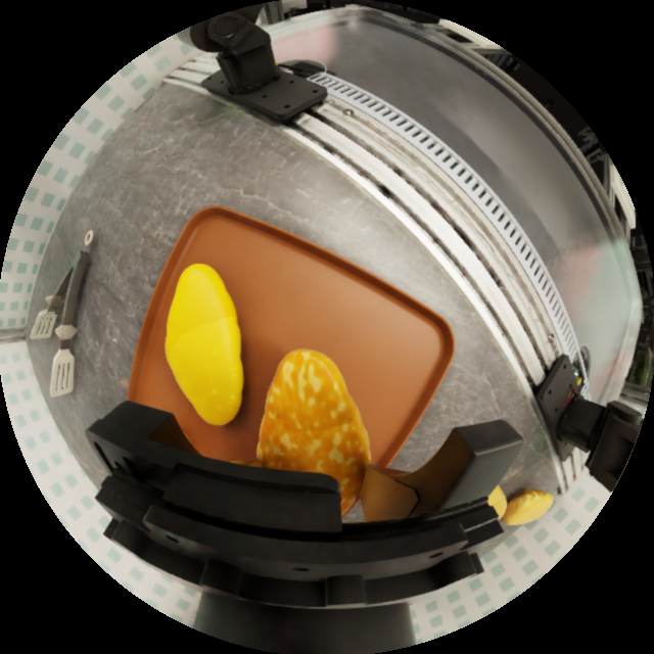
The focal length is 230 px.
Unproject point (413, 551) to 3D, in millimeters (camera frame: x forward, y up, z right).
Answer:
(18, -30, 12)

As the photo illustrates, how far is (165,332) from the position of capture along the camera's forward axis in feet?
0.60

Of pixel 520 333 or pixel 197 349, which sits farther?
pixel 520 333

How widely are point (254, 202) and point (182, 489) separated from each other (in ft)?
0.70

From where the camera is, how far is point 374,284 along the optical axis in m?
0.17

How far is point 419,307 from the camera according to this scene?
17.0cm

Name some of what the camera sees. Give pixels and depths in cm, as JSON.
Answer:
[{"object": "yellow long fake bread", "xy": [198, 311], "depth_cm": 14.6}]

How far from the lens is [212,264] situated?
17.9cm

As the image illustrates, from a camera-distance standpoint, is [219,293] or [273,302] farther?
[273,302]

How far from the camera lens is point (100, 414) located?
196 mm

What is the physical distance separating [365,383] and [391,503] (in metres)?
0.12

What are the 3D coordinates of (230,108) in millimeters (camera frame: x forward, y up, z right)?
(173, 275, -122)

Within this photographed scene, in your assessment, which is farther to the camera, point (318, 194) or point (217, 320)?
point (318, 194)

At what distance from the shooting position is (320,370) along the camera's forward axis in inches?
4.23

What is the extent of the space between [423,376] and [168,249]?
27.3cm

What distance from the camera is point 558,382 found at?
166mm

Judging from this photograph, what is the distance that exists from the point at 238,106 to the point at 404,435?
0.41m

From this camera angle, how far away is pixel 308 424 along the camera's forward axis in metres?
0.11
